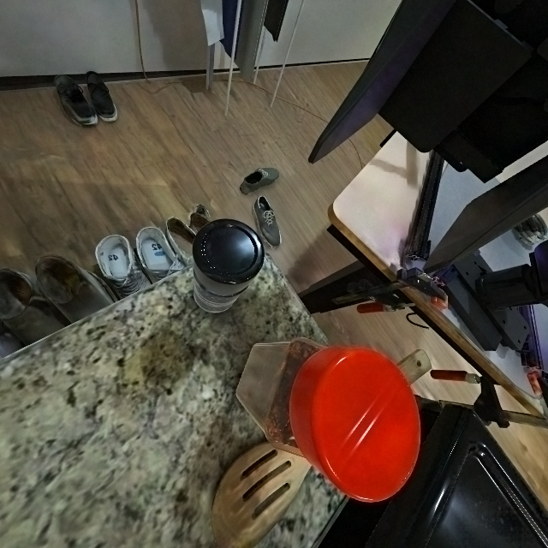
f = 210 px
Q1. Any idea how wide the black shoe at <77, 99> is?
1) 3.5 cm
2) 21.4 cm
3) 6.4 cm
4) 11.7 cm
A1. 4

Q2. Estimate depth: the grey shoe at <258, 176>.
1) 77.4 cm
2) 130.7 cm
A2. 2

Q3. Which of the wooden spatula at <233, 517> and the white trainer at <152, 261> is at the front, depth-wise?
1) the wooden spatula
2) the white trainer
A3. 1

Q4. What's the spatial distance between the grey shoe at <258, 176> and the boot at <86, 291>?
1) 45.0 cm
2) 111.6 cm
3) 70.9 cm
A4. 2

